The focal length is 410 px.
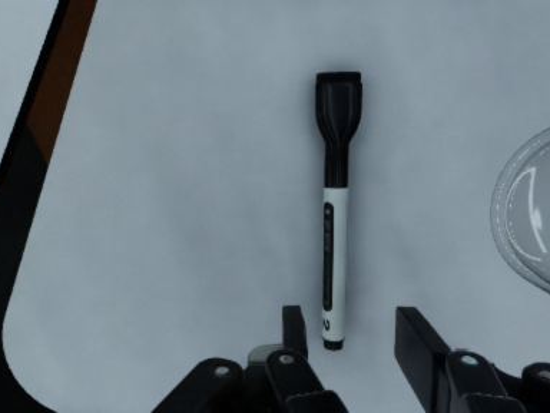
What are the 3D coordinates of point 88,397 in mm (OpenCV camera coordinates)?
(-92, 94, 199)

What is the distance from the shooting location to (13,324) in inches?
7.53

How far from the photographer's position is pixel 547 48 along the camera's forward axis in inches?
6.89

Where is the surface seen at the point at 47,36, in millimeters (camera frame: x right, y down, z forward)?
(-96, -72, 170)

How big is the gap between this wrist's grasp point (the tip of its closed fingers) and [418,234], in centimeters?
5.6

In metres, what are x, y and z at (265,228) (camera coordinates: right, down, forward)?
(-0.004, 0.010, 0.186)

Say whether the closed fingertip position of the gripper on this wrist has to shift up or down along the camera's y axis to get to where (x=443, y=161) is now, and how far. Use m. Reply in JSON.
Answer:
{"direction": "up", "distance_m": 0.069}

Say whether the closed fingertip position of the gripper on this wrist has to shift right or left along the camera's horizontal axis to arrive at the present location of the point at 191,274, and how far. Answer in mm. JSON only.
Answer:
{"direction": "left", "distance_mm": 68}

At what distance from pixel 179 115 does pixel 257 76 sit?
1.47 inches

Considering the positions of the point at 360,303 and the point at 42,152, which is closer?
the point at 360,303

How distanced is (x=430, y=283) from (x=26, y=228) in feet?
2.799

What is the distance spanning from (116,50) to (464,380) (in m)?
0.173

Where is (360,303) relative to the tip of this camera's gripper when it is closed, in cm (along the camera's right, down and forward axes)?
(1.1, -0.3, 2.8)

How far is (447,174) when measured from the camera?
18.3cm

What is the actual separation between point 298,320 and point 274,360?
32 mm

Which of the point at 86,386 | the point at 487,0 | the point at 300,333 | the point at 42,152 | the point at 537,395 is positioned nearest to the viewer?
the point at 537,395

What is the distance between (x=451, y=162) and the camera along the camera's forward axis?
18.3 cm

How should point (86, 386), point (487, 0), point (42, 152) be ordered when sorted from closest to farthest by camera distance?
point (487, 0) < point (86, 386) < point (42, 152)

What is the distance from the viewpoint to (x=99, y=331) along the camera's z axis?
0.193 meters

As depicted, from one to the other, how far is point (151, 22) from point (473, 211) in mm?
163

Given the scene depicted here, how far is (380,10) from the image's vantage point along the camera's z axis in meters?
0.171

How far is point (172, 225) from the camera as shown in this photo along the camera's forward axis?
18.5 centimetres

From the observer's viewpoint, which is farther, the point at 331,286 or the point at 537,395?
the point at 331,286

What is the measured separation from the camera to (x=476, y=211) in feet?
0.613

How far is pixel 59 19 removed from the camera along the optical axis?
17.2 centimetres

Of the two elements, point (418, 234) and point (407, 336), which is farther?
point (418, 234)

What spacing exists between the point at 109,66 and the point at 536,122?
7.31 inches
